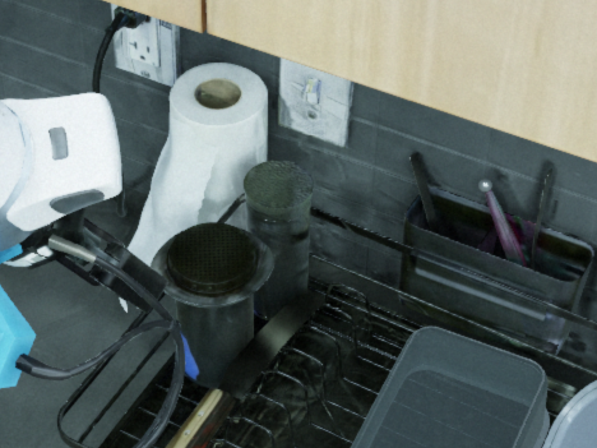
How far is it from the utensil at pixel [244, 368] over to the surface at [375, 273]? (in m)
0.23
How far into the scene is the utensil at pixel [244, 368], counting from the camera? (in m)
1.21
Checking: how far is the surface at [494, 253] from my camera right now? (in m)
1.29
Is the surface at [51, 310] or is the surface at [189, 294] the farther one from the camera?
surface at [51, 310]
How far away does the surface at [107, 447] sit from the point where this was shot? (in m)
1.21
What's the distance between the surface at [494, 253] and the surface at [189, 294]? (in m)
0.28
